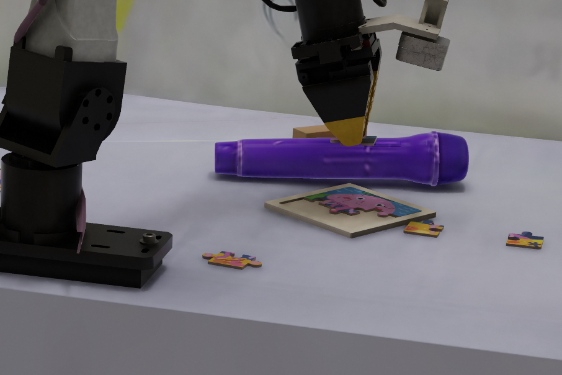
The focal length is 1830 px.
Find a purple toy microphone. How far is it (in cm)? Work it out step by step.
Pixel: (438, 164)
Edges: (214, 158), (468, 158)
Apparent span = 468 − 214 = 254 px
Actual span ≈ 23.5 cm
Depth = focal length × actual span ÷ apparent span = 1830 × 23.5 ÷ 254 = 169.3 cm
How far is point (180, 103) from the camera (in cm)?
197.6
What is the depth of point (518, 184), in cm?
174.1
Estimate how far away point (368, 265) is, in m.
1.483
